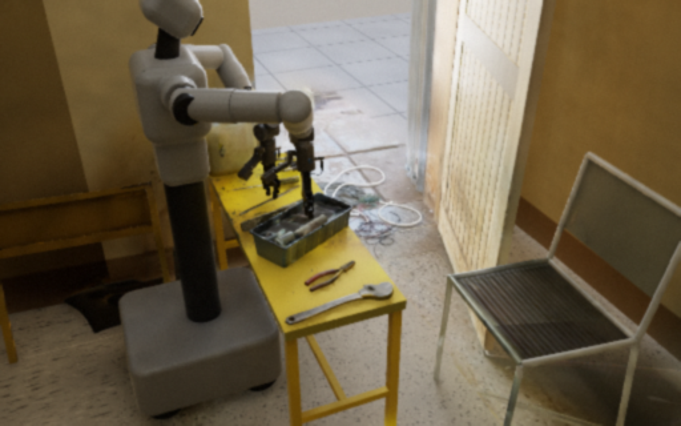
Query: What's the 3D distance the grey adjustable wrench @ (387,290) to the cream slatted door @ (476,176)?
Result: It's about 0.84 metres.
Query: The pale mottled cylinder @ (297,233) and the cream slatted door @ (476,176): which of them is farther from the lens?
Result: The cream slatted door lies farther out.
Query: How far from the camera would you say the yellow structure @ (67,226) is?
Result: Looks like 2.51 metres.
